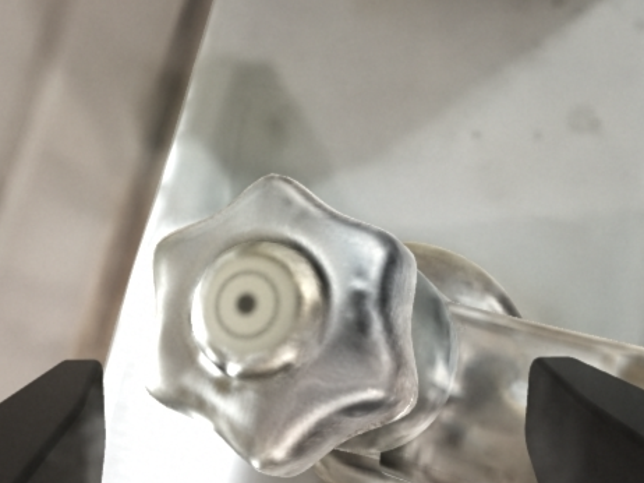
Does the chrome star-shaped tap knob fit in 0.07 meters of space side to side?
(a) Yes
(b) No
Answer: (a)
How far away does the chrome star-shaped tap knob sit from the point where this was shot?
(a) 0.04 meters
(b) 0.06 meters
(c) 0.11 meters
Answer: (c)
